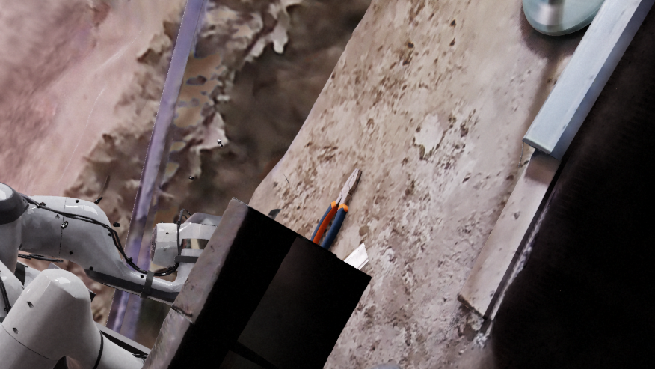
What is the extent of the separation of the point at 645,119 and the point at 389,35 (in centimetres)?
82.7

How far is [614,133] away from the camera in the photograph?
3.92 meters

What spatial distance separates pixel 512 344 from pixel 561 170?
321mm

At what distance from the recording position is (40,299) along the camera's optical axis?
3.71 metres

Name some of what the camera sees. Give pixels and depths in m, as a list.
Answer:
- long purple strip (146,191): 5.168 m
- pale long board (506,254): 3.975 m
- pale blue metal channel (588,86): 3.952 m

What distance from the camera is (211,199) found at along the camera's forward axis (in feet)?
17.62

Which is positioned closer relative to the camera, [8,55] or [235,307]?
[235,307]

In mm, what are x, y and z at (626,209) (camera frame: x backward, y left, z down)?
(-3810, -490, 40)

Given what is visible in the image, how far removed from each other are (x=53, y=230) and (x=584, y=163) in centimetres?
92.9

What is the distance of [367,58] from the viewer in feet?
15.07

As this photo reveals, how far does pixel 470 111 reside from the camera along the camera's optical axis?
167.53 inches

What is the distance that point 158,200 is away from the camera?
17.214ft

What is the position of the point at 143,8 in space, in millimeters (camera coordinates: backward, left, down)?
(-5348, 423, -405)

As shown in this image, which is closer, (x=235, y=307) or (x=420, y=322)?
(x=235, y=307)

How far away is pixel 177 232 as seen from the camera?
13.548ft

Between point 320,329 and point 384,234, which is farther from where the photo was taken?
point 384,234

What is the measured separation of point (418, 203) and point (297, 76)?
121.4cm

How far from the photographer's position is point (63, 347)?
12.240 feet
